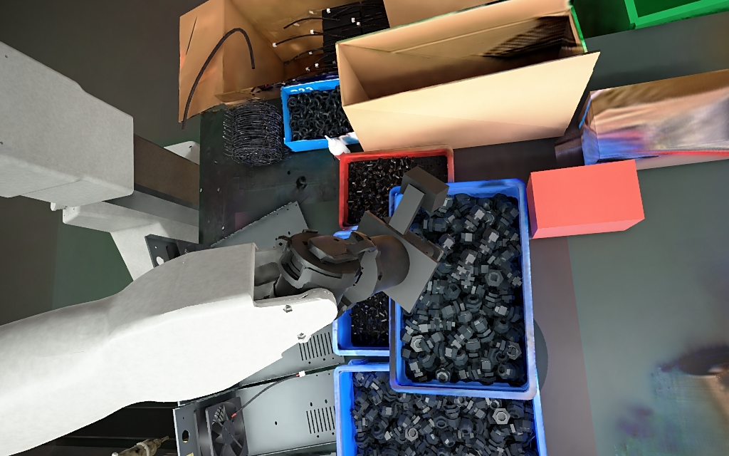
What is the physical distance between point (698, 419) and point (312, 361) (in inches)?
22.13

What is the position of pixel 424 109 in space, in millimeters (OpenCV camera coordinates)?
(79, -156, 591)

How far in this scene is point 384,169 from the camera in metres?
0.750

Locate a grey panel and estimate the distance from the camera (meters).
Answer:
(289, 432), 0.754 meters

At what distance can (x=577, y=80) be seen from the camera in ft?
1.815

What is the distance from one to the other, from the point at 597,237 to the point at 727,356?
0.736 feet

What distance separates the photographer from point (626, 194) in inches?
23.30

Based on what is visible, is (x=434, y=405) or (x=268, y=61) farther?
(x=268, y=61)

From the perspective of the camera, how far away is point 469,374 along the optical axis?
0.568m

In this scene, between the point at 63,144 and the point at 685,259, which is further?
the point at 63,144

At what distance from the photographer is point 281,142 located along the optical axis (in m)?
0.837

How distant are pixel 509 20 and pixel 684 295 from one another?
0.453 m

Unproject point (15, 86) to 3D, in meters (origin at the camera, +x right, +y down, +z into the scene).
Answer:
(-0.519, -0.210, 0.669)

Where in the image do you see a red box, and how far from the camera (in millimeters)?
[552,192], 617 millimeters

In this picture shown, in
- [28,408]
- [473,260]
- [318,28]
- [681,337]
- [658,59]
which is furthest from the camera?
[318,28]

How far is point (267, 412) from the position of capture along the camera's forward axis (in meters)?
0.771

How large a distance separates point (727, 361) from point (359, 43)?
2.147 ft

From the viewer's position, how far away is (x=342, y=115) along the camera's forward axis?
79.4cm

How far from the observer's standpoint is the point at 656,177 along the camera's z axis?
26.44 inches
